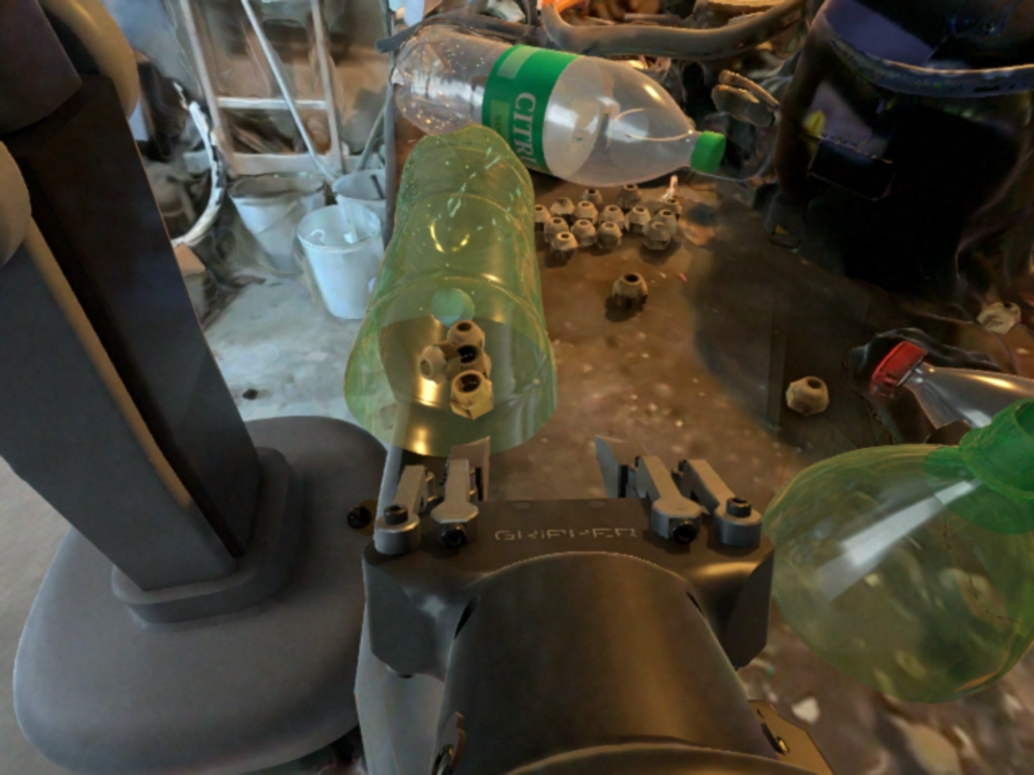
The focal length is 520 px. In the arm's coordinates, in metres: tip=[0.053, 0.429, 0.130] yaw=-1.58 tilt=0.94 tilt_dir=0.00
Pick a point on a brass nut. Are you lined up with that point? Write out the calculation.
Brass nut: pixel (632, 295)
Where the gripper would land if lowered straight down: (539, 508)
Gap right in the image ≈ 0.074 m
Gap up in the image ≈ 0.164 m
Image right, in the arm's axes = (cos(yaw), sin(yaw)) = (cos(-1.58), sin(-1.58)) = (-0.009, -1.000)
Image up, in the arm's axes = (-sin(yaw), cos(yaw)) = (1.000, -0.009)
Move = gap right × image right + gap up × image up = 0.074 × (-0.009, -1.000) + 0.164 × (1.000, -0.009) = (0.163, -0.075) m
New position = tip + move = (0.053, 0.429) + (0.163, -0.075) = (0.216, 0.354) m
Distance to move = √(0.163² + (-0.075)²) = 0.179 m
Lined up (within 0.02 m)? 0.179 ≥ 0.02, so no
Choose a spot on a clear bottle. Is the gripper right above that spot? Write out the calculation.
Clear bottle: pixel (571, 120)
Where the gripper would land if lowered straight down: (539, 508)
Gap right in the image ≈ 0.040 m
Gap up in the image ≈ 0.318 m
Image right, in the arm's axes = (cos(yaw), sin(yaw)) = (cos(-1.58), sin(-1.58)) = (-0.009, -1.000)
Image up, in the arm's axes = (-sin(yaw), cos(yaw)) = (1.000, -0.009)
Move = gap right × image right + gap up × image up = 0.040 × (-0.009, -1.000) + 0.318 × (1.000, -0.009) = (0.318, -0.043) m
New position = tip + move = (0.053, 0.429) + (0.318, -0.043) = (0.371, 0.386) m
Distance to move = √(0.318² + (-0.043)²) = 0.321 m
Lined up (within 0.02 m)? 0.321 ≥ 0.02, so no
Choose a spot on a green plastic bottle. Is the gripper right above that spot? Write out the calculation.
Green plastic bottle: pixel (490, 269)
Where the gripper would land if lowered straight down: (539, 508)
Gap right in the image ≈ -0.022 m
Gap up in the image ≈ 0.078 m
Image right, in the arm's axes = (cos(yaw), sin(yaw)) = (cos(-1.58), sin(-1.58)) = (-0.009, -1.000)
Image up, in the arm's axes = (-sin(yaw), cos(yaw)) = (1.000, -0.009)
Move = gap right × image right + gap up × image up = -0.022 × (-0.009, -1.000) + 0.078 × (1.000, -0.009) = (0.078, 0.021) m
New position = tip + move = (0.053, 0.429) + (0.078, 0.021) = (0.131, 0.450) m
Distance to move = √(0.078² + 0.021²) = 0.081 m
Lined up (within 0.02 m)? 0.081 ≥ 0.02, so no
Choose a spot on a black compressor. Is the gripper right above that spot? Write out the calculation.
Black compressor: pixel (867, 65)
Where the gripper would land if lowered straight down: (539, 508)
Gap right in the image ≈ 0.223 m
Gap up in the image ≈ 0.240 m
Image right, in the arm's axes = (cos(yaw), sin(yaw)) = (cos(-1.58), sin(-1.58)) = (-0.009, -1.000)
Image up, in the arm's axes = (-sin(yaw), cos(yaw)) = (1.000, -0.009)
Move = gap right × image right + gap up × image up = 0.223 × (-0.009, -1.000) + 0.240 × (1.000, -0.009) = (0.238, -0.225) m
New position = tip + move = (0.053, 0.429) + (0.238, -0.225) = (0.291, 0.204) m
Distance to move = √(0.238² + (-0.225)²) = 0.328 m
Lined up (within 0.02 m)? 0.328 ≥ 0.02, so no
